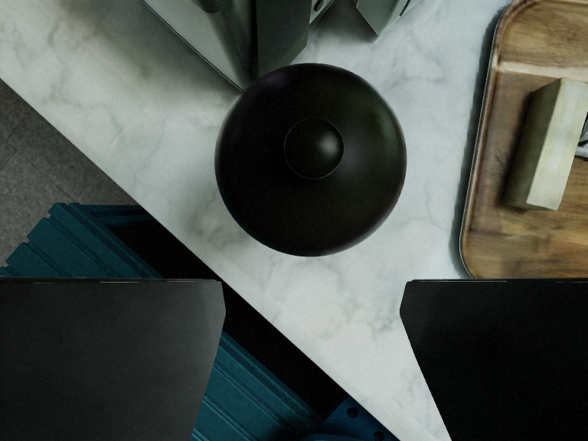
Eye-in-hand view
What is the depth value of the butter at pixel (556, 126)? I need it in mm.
approx. 287 mm
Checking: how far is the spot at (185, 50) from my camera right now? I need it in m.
approx. 0.334 m
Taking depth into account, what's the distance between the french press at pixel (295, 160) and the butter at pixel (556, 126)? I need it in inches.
approx. 11.6 in
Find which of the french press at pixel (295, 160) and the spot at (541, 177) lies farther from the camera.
the spot at (541, 177)
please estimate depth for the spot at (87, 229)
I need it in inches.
approx. 16.8 in
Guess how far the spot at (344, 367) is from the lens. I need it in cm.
approx. 34.8 cm
